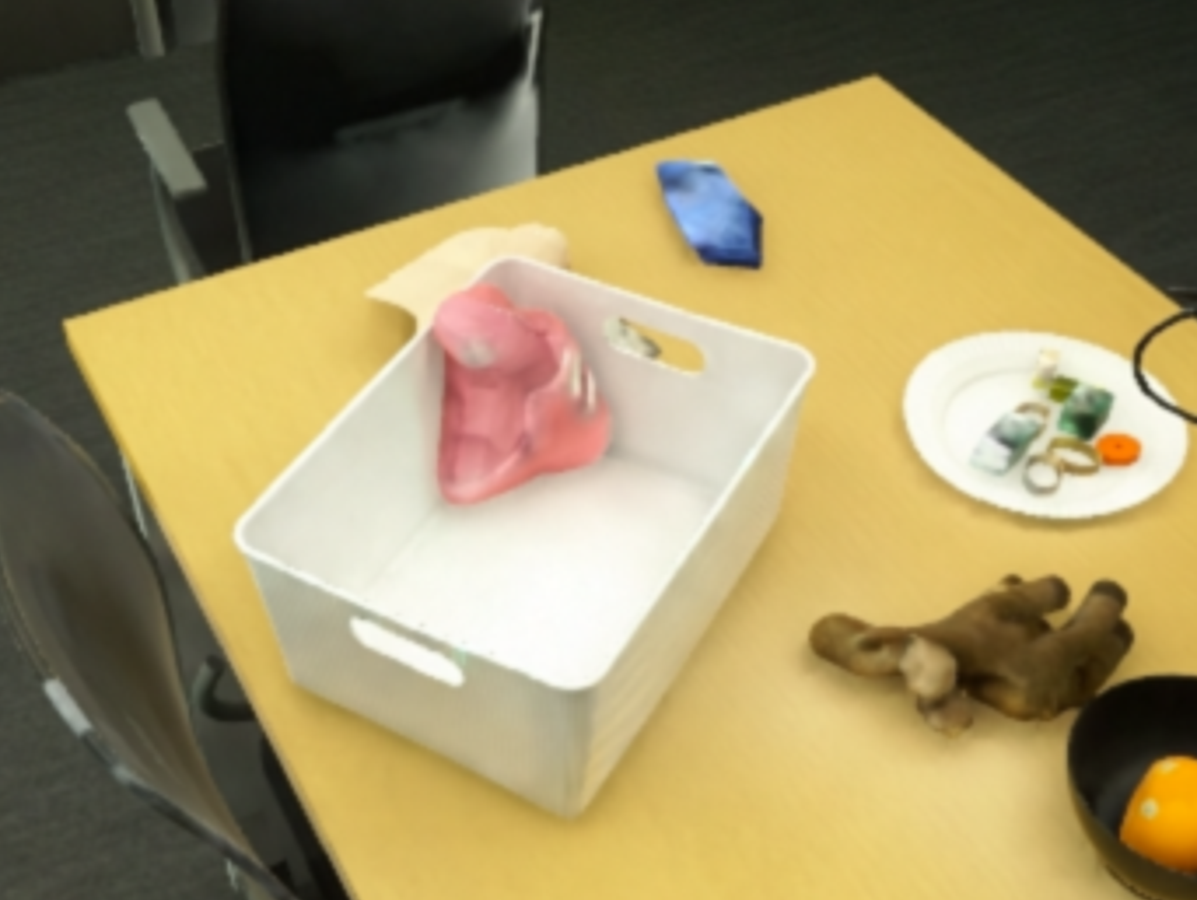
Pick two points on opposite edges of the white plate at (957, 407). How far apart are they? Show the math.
Actual span ≈ 22.2 cm
Opposite edges: (907, 390), (1182, 459)
Span in pixels = √((1182 − 907)² + (459 − 390)²) = 284 px
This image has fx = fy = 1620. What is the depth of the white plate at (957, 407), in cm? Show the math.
Depth = focal length × actual span / span in pixels = 1620 × 22.2 / 284 = 126.6 cm
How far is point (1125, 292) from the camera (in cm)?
148.2
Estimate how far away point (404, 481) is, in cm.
128.1
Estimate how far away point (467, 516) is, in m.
1.337
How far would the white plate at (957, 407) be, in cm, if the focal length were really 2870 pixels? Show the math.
Depth = focal length × actual span / span in pixels = 2870 × 22.2 / 284 = 224.3 cm
